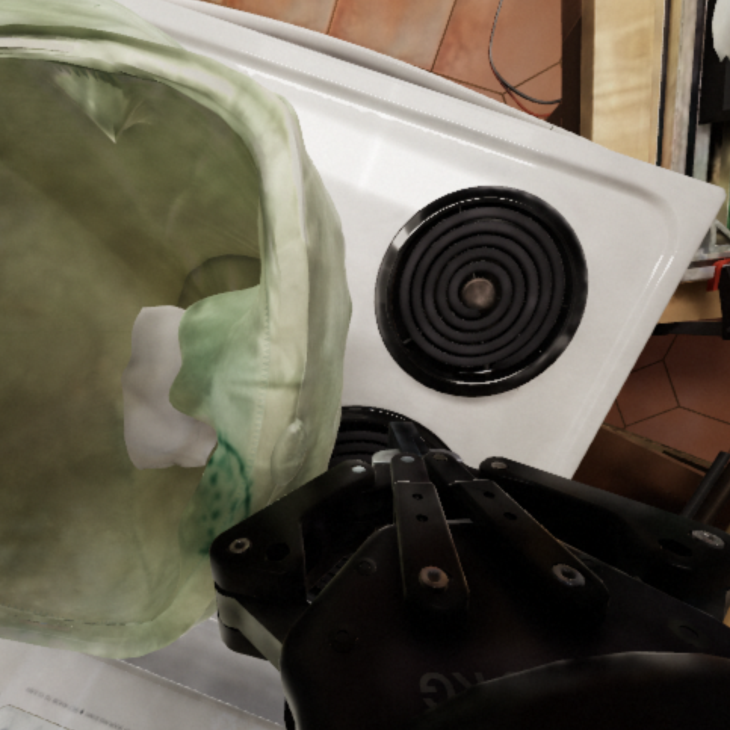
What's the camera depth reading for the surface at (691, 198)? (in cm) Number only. 32.2
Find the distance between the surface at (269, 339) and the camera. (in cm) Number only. 13.5
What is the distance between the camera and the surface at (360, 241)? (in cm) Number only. 32.5
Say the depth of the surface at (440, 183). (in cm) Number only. 32.2
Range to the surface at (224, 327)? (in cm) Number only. 16.0
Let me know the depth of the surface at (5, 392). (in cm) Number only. 17.4
